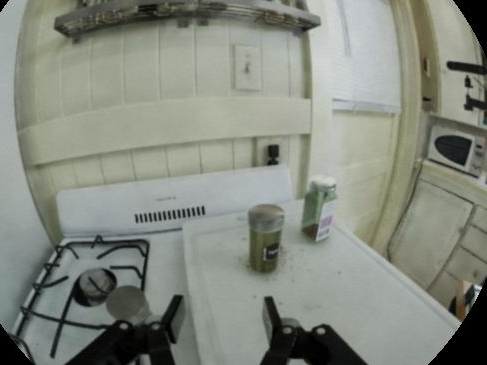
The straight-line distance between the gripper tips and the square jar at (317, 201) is 19.2 cm.
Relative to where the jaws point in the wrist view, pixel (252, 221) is 4.9 cm up.
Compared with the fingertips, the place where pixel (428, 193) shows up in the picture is higher.
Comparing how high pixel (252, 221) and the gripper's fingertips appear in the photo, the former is higher.
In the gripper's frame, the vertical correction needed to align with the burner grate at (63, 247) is 5.4 cm down.
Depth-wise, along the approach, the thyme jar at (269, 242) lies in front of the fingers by 8.2 cm.
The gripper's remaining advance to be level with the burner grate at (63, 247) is 14.2 cm.
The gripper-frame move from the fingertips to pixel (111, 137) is 25.8 cm to the left, 18.2 cm up and 23.1 cm forward.
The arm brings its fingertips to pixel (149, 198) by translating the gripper 17.2 cm to the left, 4.9 cm up and 26.4 cm forward.
